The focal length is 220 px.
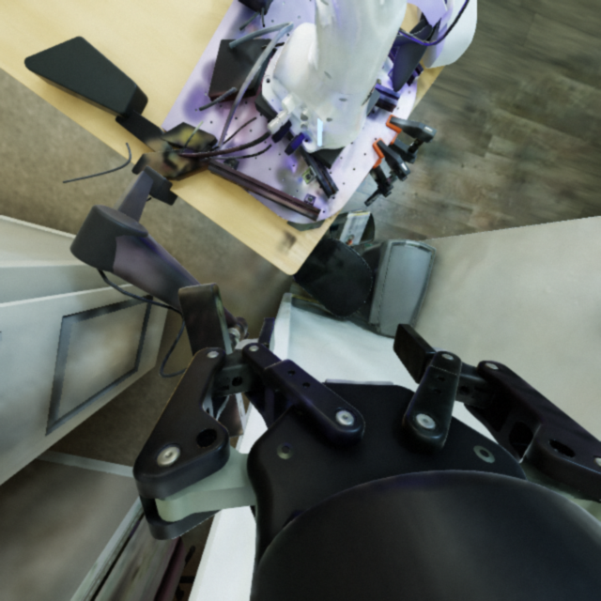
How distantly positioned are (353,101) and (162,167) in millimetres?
424

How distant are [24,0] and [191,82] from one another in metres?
0.365

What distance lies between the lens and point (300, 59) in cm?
37.2

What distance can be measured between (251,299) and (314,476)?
5.417 ft

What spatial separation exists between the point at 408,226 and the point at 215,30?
147.9 centimetres

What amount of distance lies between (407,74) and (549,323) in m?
0.672

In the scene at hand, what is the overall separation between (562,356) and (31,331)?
1.547 m

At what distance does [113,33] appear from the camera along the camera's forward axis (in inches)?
19.02

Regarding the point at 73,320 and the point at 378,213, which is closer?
the point at 73,320

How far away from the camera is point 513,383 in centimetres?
9.8

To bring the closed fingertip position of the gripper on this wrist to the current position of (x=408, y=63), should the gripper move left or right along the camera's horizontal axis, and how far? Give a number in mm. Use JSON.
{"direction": "right", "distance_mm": 197}

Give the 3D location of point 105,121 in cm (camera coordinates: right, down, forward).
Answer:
(-44.4, -40.8, 51.2)

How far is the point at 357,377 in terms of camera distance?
0.608m

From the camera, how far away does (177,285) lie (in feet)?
0.904

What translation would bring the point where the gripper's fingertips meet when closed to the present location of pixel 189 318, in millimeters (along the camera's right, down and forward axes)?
(-134, -1, 51)

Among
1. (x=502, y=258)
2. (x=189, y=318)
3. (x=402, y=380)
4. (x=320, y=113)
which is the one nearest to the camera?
(x=189, y=318)

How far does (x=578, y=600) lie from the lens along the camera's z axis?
2.4 cm

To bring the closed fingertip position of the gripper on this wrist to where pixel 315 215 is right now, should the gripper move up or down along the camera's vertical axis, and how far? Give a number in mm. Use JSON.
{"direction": "up", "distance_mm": 219}

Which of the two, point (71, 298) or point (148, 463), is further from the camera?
point (71, 298)

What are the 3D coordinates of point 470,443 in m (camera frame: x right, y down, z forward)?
(0.055, 0.046, 0.072)

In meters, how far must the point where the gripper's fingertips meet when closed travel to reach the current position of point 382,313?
0.977

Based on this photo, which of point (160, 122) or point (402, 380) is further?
point (402, 380)

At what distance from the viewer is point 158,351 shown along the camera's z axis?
5.625ft

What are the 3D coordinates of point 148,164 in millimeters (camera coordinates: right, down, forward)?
(-343, -307, 508)

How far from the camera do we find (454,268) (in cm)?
94.9

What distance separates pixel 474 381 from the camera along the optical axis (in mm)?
109

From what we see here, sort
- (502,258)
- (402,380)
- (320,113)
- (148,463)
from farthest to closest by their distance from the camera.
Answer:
1. (502,258)
2. (402,380)
3. (320,113)
4. (148,463)
